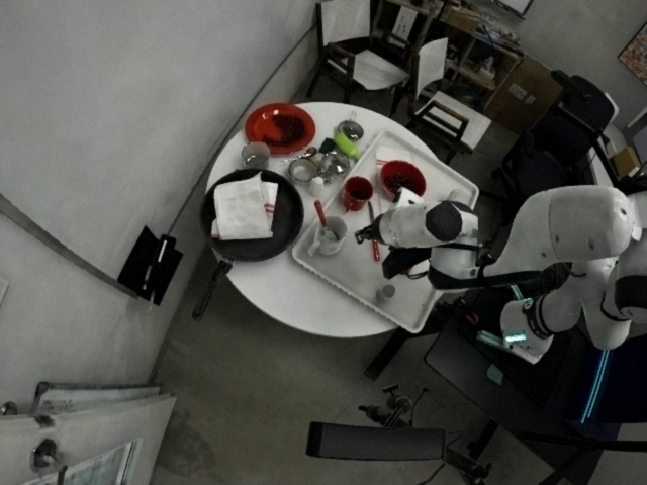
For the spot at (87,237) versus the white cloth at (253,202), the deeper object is the white cloth at (253,202).
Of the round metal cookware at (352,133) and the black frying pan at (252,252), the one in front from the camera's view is the black frying pan.
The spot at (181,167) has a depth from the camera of 973 mm.
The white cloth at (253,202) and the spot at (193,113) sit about 391 mm from each other.
